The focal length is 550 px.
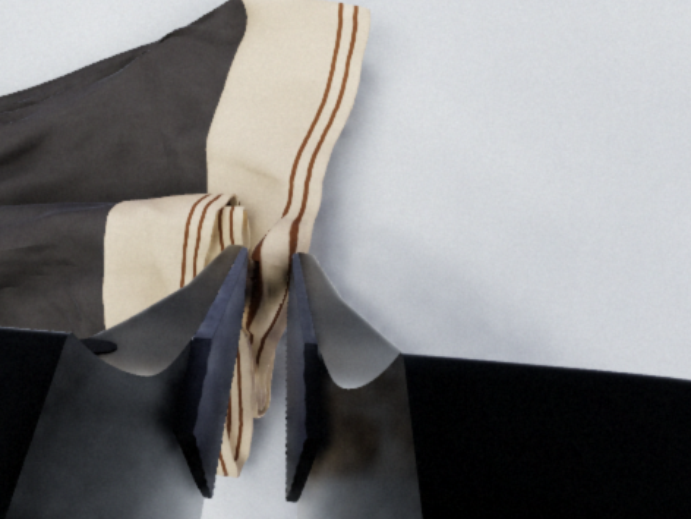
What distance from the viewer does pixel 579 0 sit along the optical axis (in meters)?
0.203

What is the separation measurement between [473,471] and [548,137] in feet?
0.626

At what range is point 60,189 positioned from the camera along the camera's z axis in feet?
0.584

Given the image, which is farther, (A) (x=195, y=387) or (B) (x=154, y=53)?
(B) (x=154, y=53)

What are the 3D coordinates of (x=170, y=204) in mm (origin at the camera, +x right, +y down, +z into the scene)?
(-53, -16, 160)

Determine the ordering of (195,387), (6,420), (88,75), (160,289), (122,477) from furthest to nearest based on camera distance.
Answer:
(88,75) → (160,289) → (195,387) → (122,477) → (6,420)

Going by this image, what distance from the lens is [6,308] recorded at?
168 millimetres

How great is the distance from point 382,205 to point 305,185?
0.047 m

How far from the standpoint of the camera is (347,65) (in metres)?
0.168

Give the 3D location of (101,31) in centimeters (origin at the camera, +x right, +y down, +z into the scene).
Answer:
(-8.8, -8.2, 19.0)

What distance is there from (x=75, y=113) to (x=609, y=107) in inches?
7.15

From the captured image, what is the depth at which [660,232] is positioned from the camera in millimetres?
209

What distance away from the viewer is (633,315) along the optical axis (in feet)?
0.685

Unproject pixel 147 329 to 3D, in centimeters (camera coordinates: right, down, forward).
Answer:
(-3.1, 1.1, 8.2)

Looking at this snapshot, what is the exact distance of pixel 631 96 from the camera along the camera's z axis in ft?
0.676

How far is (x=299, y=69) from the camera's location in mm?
169

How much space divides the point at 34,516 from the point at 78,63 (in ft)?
0.647

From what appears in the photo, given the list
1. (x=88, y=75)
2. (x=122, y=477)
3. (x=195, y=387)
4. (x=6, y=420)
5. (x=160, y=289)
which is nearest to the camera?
(x=6, y=420)

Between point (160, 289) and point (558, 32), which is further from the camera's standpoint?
point (558, 32)

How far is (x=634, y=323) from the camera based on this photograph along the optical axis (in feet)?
0.686

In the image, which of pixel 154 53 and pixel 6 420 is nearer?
pixel 6 420

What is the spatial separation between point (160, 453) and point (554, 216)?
0.173 metres

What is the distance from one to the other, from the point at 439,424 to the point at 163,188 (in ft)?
0.541
